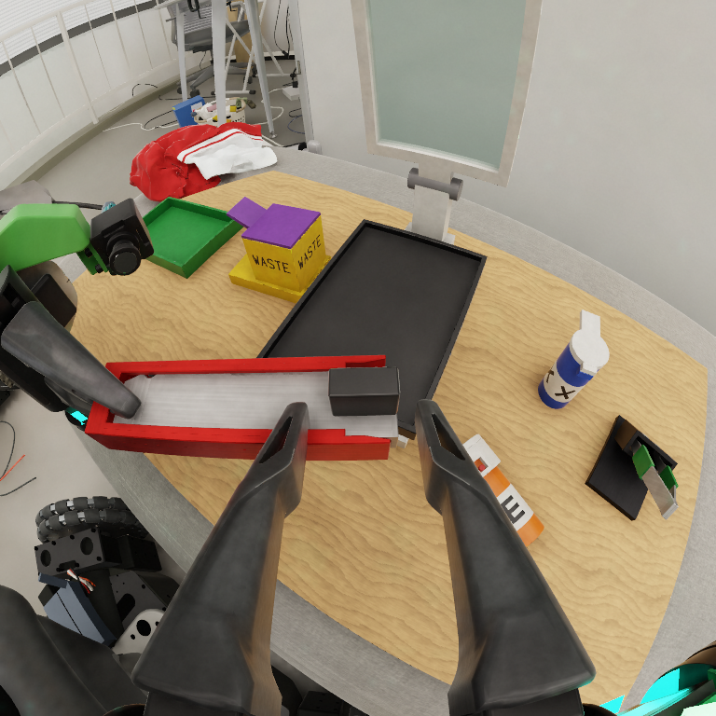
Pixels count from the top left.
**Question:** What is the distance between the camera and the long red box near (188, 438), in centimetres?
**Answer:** 9.6 centimetres

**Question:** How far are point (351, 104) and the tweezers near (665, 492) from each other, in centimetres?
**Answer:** 80.8 centimetres

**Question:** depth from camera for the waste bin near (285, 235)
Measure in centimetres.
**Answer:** 24.6 centimetres

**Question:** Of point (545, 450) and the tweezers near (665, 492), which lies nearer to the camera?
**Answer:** the tweezers near (665, 492)

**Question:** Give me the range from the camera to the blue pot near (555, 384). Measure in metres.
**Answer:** 0.214 metres

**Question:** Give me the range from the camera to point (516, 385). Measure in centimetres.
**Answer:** 24.1 centimetres

